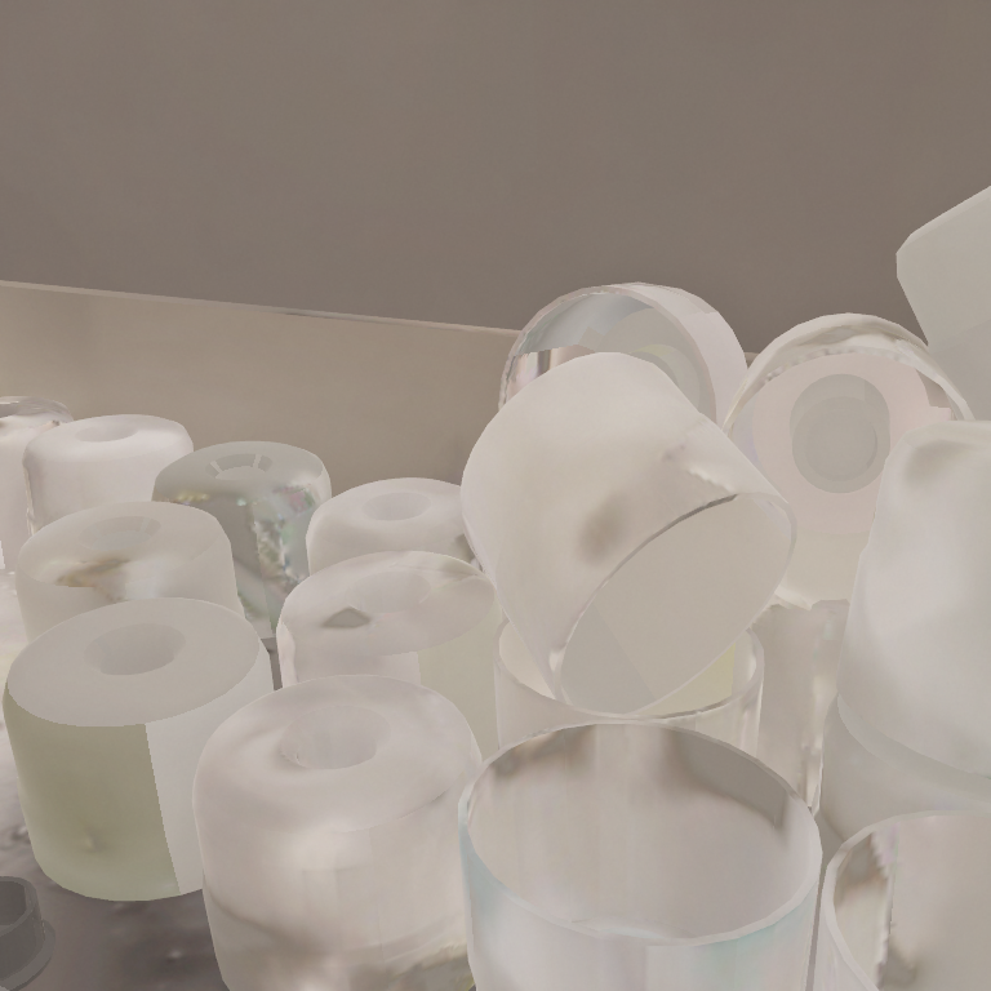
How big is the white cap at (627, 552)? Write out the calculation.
Physical size ≈ 7.8 cm
Opposite edges: (498, 411), (721, 655)
Size in pixels = √((721 − 498)² + (655 − 411)²) = 331 px
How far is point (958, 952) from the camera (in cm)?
18.8
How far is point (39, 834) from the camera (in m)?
0.229
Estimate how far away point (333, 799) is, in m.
0.185
